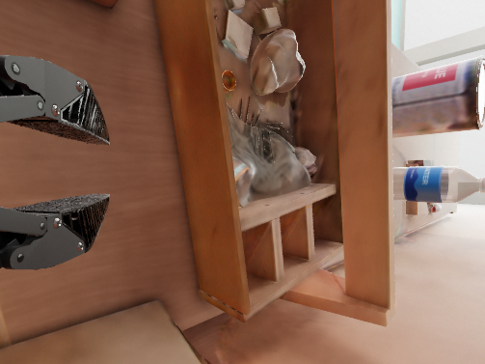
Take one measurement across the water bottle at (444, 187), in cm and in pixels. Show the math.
True size ~ 7.5 cm
Endpoints: (444, 166), (444, 202)
Size in pixels = 202 - 166 = 36 px
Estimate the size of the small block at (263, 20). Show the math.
True size ~ 4.1 cm
Endpoints: (252, 25), (278, 16)
Size in pixels = sqrt((278 - 252)**2 + (25 - 16)**2) = 28 px
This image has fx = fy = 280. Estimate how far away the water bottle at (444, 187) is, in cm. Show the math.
Distance from the camera = focal length * true size / size in pixels = 280 * 7.5 / 36 = 58.3 cm
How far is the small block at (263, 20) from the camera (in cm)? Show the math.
Distance from the camera = focal length * true size / size in pixels = 280 * 4.1 / 28 = 41.0 cm
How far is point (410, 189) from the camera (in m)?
0.602
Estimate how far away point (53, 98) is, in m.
0.121
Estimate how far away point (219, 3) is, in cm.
38.1
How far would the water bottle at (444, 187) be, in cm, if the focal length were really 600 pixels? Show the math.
Distance from the camera = focal length * true size / size in pixels = 600 * 7.5 / 36 = 125.0 cm
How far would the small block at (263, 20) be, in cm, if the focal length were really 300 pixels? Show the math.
Distance from the camera = focal length * true size / size in pixels = 300 * 4.1 / 28 = 43.9 cm
